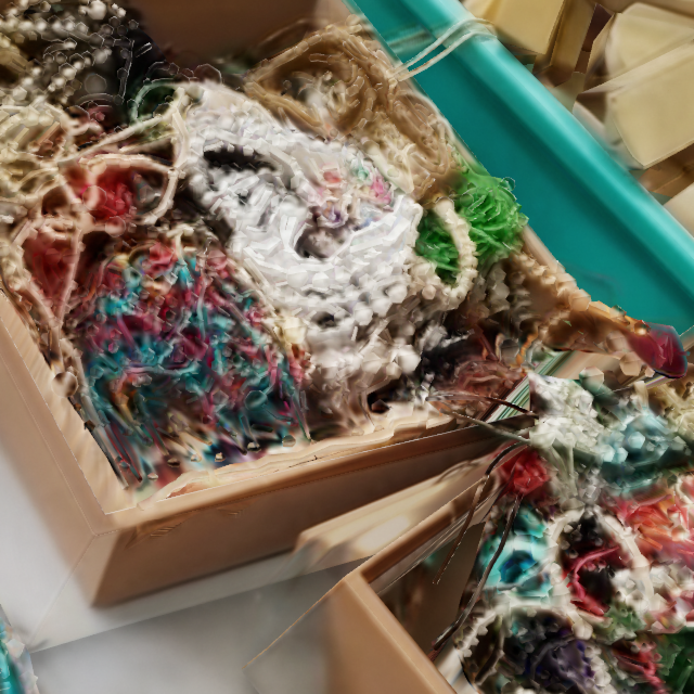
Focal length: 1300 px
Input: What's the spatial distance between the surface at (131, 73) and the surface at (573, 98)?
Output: 8.0 inches.
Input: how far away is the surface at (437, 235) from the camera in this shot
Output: 18.1 inches.
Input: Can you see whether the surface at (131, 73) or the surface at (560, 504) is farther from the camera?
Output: The surface at (131, 73).
